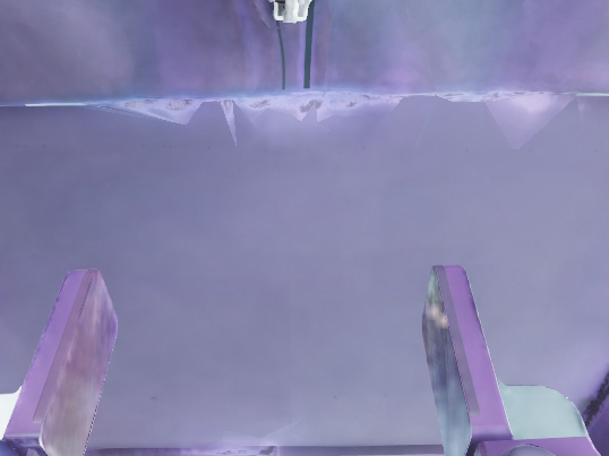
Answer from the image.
Measured from the camera, the closer of the surface at (305, 283) and the surface at (358, 398) is the surface at (305, 283).
Measured from the camera, the closer of the surface at (452, 223) and the surface at (483, 341) is the surface at (483, 341).
Measured from the camera, the closer of the surface at (61, 298) and the surface at (120, 137) is the surface at (61, 298).
The range from the camera to the surface at (273, 14) is 0.141 m.
